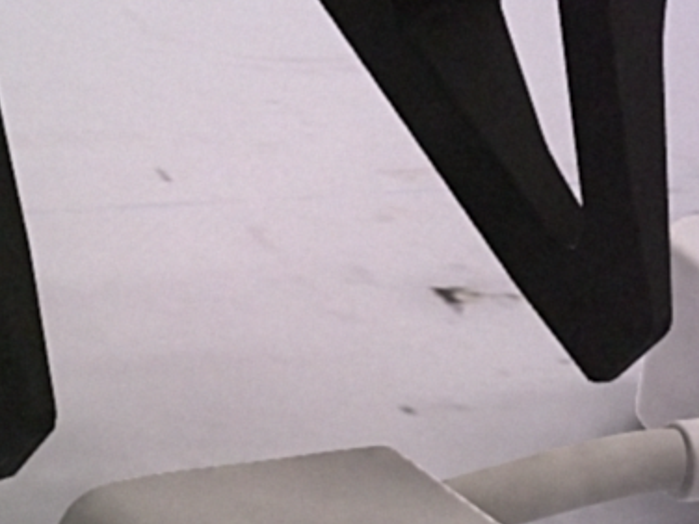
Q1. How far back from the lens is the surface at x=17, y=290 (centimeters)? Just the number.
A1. 33.1

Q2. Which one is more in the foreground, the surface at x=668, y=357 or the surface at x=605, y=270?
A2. surface at x=605, y=270

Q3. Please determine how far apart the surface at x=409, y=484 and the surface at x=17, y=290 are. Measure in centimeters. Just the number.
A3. 6.4

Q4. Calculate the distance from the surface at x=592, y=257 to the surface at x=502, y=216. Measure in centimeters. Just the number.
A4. 1.8

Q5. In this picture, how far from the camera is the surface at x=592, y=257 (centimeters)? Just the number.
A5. 38.2

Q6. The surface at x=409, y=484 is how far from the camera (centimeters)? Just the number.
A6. 37.6

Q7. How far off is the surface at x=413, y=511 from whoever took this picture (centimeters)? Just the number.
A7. 36.9

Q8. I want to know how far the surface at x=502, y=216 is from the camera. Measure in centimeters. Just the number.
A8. 39.6

